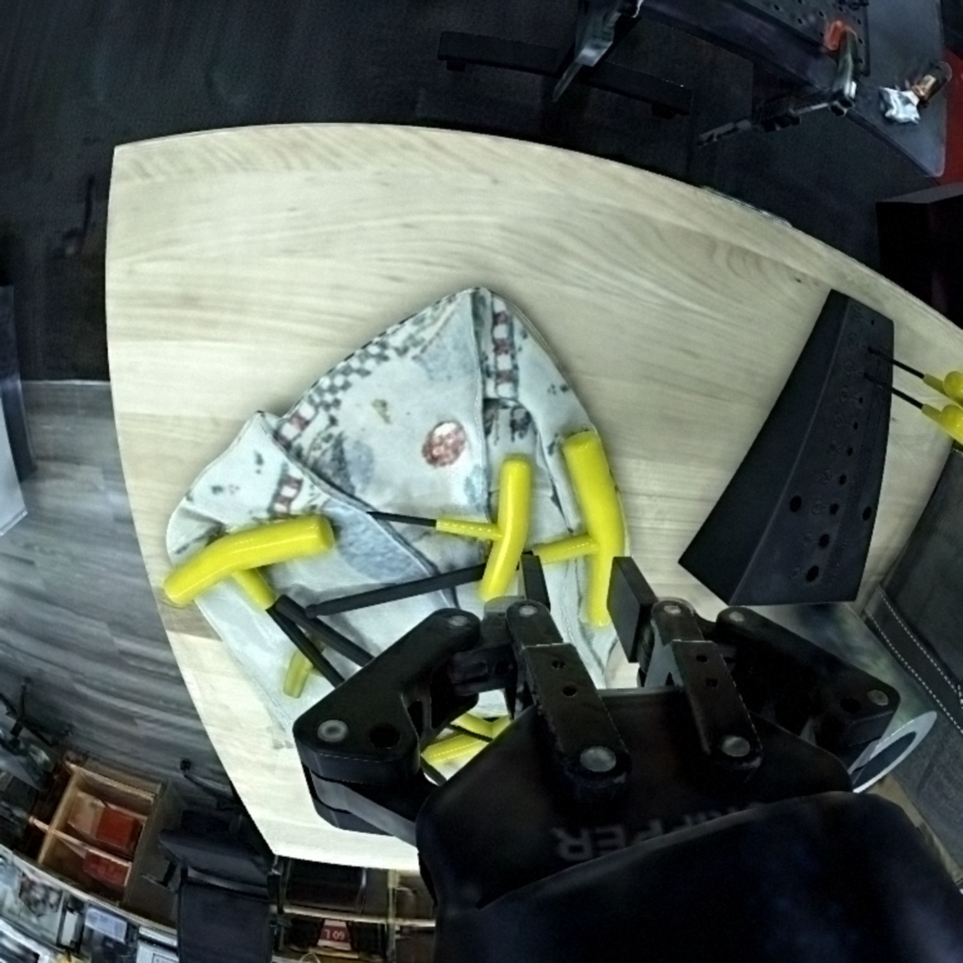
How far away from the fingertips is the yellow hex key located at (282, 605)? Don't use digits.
One hundred seventy-three millimetres
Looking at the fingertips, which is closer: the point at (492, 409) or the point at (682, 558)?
The point at (492, 409)
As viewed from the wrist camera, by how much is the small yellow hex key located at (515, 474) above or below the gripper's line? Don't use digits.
Up twenty-three millimetres
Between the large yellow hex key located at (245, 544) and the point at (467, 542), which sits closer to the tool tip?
The point at (467, 542)
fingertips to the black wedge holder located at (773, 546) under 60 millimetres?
No
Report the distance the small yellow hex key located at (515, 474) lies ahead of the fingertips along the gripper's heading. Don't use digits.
Sixty-six millimetres
